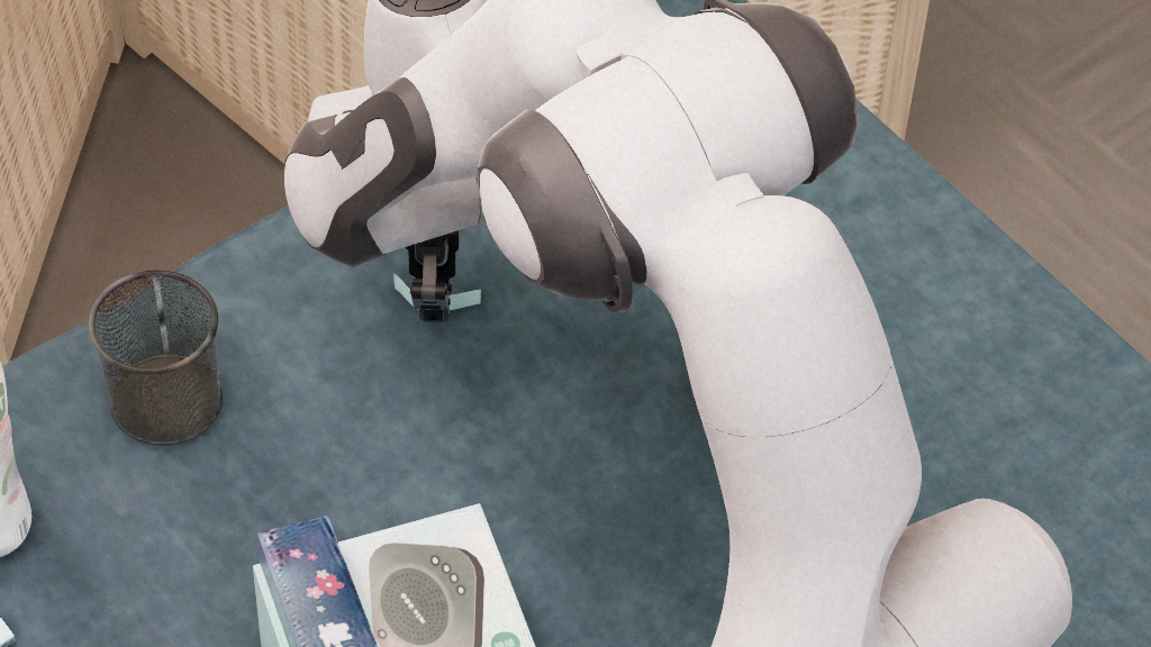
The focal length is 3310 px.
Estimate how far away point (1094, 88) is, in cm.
362.3
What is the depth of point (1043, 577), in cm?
189.8
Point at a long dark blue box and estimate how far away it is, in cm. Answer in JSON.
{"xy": [311, 601], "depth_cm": 216.2}
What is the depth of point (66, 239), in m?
3.466
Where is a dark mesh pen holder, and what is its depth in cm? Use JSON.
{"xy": [154, 388], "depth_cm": 243.0}
